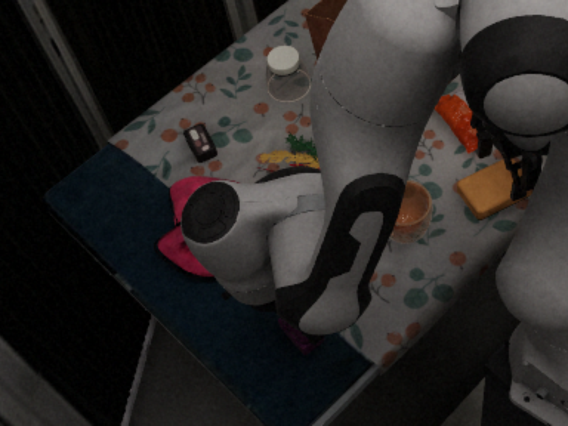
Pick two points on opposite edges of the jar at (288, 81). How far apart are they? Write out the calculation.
Real size ≈ 7.5 cm
Edge pixels: (266, 86), (310, 77)
Apparent size = √((310 - 266)² + (86 - 77)²) = 45 px
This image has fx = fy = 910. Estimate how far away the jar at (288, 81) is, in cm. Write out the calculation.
Depth = focal length × real size / apparent size = 910 × 7.5 / 45 = 151.7 cm
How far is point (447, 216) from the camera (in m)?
1.377
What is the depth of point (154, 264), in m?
1.374
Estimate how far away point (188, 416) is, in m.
2.000
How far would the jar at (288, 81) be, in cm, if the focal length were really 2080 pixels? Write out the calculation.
Depth = focal length × real size / apparent size = 2080 × 7.5 / 45 = 346.7 cm
